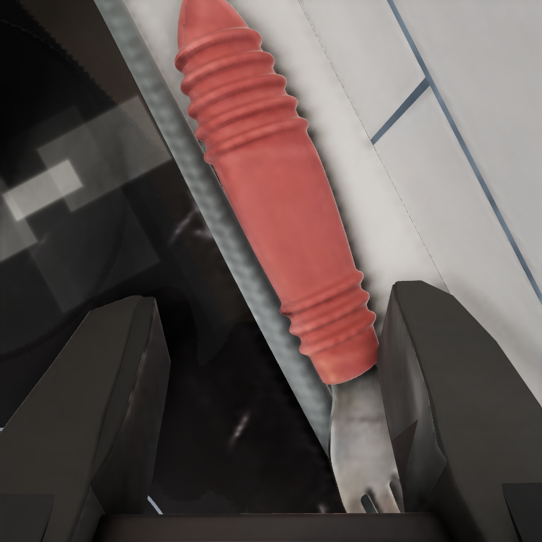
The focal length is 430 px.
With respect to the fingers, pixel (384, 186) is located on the right.
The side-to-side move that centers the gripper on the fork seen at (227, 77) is 10 mm to the left.
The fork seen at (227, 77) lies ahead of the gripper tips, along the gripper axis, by 33 mm.
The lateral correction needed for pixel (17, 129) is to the left.
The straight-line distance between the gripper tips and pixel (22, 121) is 74 mm.
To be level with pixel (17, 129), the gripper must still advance 33 mm.
